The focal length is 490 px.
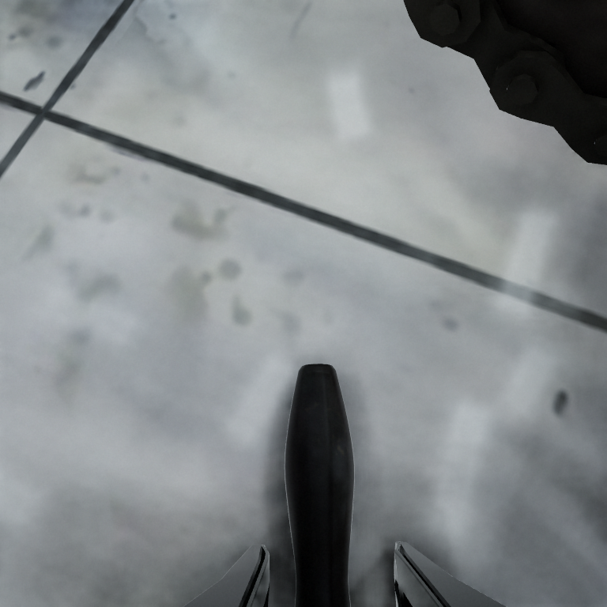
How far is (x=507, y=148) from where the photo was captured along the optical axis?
0.22m

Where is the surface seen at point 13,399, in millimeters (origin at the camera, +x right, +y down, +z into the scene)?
(-109, 36, 183)

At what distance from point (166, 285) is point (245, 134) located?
0.08 meters

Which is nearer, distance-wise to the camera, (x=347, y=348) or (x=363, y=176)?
(x=347, y=348)

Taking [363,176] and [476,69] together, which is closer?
[363,176]

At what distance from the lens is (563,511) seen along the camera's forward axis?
16.9cm

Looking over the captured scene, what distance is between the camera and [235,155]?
0.22 m

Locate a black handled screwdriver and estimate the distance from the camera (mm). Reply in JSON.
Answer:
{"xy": [318, 423], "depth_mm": 157}

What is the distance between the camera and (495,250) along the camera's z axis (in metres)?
0.20

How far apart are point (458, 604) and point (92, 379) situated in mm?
142

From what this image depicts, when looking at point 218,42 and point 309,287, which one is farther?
point 218,42

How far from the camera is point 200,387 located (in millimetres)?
184

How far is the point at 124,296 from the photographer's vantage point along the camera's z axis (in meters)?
0.20

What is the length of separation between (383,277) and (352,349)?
1.30 inches

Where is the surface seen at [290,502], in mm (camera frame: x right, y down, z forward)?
(-4, 63, 155)

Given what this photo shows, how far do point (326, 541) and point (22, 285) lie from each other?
0.15 metres

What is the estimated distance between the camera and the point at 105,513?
0.17 metres

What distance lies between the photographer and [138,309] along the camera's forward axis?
195 millimetres
